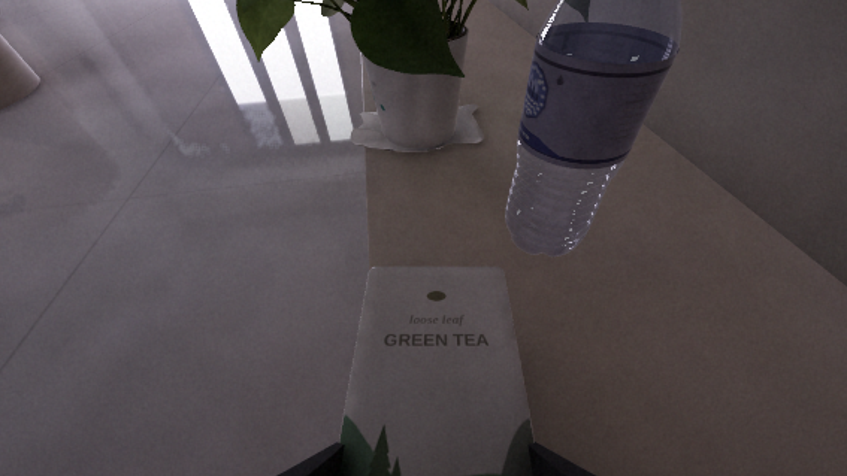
how far left right up down to get on the clear water bottle at (596,18)
Roughly is fine. Answer in a sentence. Answer: To point right at the clear water bottle at (596,18), I need to shift 7 cm to the right and 16 cm up.
Before grasping the green potted plant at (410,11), should you move the gripper right? Answer: no
sideways offset the white wavy-edged mat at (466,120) vs gripper
Roughly is fine. Answer in a sentence. Answer: Relative to the jaws, the side-to-side position of the white wavy-edged mat is 4 cm to the right.
How far up or down in the gripper frame must the TCP shift to be aligned with the green potted plant? Roughly is fine. Answer in a sentence. Answer: For the arm to point straight at the green potted plant, its up/down shift in the gripper's own frame is 20 cm up.
How far does the hand need to go straight ahead to be even with the clear water bottle at (596,18)? Roughly is fine. Answer in a sentence. Answer: Ignoring sideways offset, the clear water bottle at (596,18) is ahead of the fingertips along the gripper's axis by 5 cm.
